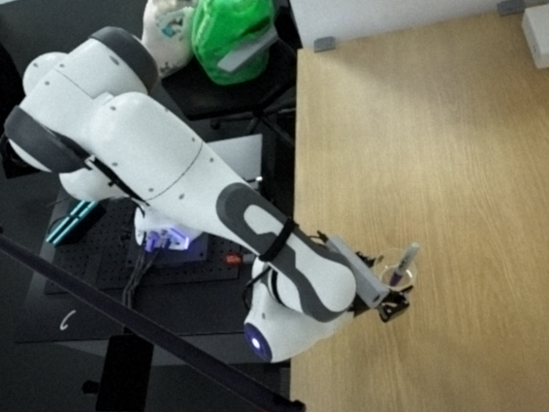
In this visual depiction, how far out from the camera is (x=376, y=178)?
1.09 metres

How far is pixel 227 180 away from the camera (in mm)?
533

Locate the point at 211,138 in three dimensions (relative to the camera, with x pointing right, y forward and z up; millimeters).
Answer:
(-352, 2347, 382)

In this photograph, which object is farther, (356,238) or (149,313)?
(149,313)

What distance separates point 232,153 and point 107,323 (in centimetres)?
59.0

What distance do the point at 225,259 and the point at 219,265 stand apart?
23 millimetres

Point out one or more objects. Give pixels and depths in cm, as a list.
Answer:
- white box (548, 28): 108.9 cm
- marker (401, 271): 83.8 cm

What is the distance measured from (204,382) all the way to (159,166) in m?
1.45

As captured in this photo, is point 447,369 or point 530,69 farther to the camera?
point 530,69

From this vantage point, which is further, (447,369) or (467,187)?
(467,187)

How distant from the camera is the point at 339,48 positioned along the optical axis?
4.423ft

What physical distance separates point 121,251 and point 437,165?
35.18 inches

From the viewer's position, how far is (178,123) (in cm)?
52.1

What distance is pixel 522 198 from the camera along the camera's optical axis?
958 millimetres

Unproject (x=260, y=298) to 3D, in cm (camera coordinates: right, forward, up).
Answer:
(-2.2, 65.3, -14.3)

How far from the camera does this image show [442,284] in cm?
91.9

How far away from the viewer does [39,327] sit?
3.858ft

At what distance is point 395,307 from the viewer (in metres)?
0.77
